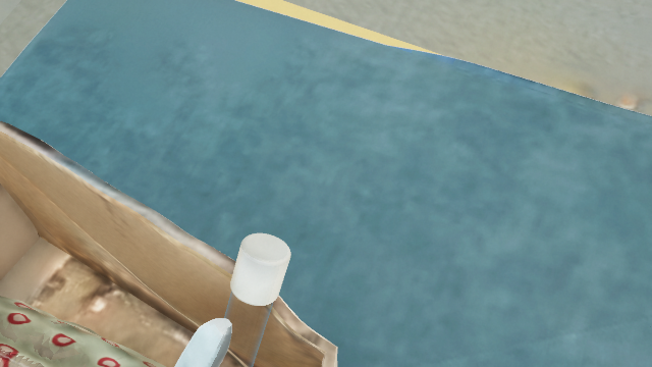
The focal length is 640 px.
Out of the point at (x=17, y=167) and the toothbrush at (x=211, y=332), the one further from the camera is the point at (x=17, y=167).
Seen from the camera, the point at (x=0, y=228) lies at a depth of 389 mm.
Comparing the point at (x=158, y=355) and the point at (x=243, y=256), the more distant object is the point at (x=158, y=355).
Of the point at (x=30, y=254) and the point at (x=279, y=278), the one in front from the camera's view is the point at (x=279, y=278).
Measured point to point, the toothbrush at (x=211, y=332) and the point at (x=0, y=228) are 220 mm apart.
